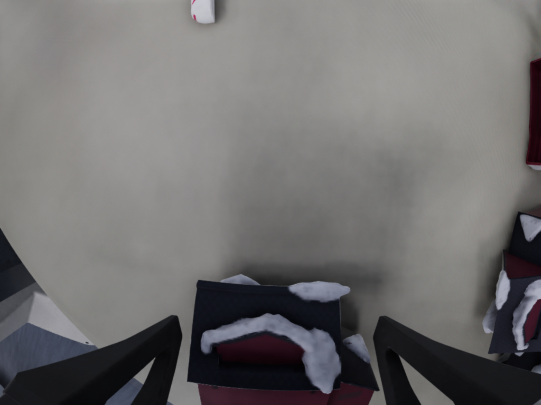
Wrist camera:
camera range to point column 214, row 367 - 8.3cm
lens-to-point column 3, row 260 distance - 25.5cm
point column 242, row 322 depth from viewpoint - 9.2cm
